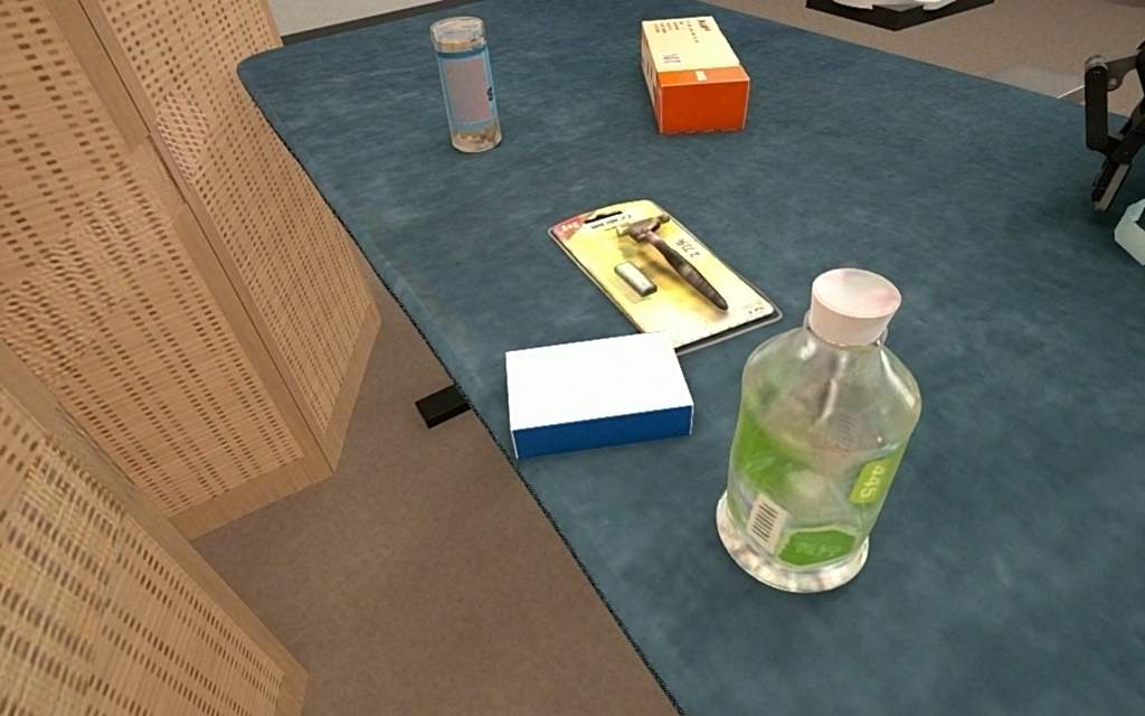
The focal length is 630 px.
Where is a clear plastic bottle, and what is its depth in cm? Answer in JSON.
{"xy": [857, 422], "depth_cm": 21.7}
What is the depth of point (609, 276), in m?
0.476
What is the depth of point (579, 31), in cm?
96.0
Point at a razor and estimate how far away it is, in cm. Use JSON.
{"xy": [633, 244], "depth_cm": 50.7}
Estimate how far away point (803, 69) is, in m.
0.775
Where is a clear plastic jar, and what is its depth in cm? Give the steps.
Location: (467, 72)
Opposite edges: (460, 44), (478, 151)
Apparent span = sqrt((478 - 460)^2 + (151 - 44)^2) = 109 px
Actual span ≈ 10.3 cm
Distance = focal length * actual span / apparent span = 630 * 10.3 / 109 = 59.5 cm
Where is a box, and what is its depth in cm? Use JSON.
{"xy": [702, 75], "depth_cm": 64.2}
